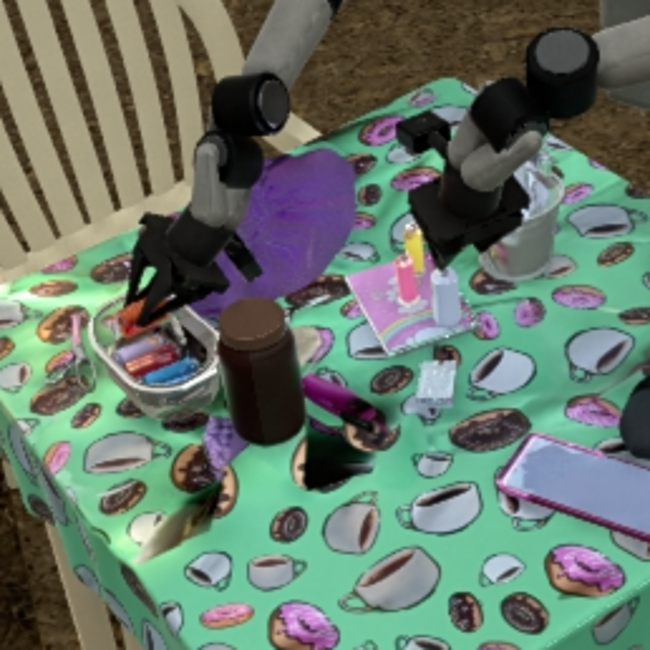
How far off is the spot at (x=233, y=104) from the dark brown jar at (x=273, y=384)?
~0.28 metres
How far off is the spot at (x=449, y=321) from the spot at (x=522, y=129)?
~0.33 metres
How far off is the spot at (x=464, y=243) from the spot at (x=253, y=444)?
~0.30 metres
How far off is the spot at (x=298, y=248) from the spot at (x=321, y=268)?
~0.05 metres
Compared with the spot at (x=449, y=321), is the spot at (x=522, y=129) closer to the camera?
yes
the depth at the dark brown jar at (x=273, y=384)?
~1.47 metres
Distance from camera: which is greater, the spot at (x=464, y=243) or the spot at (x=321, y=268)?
the spot at (x=321, y=268)
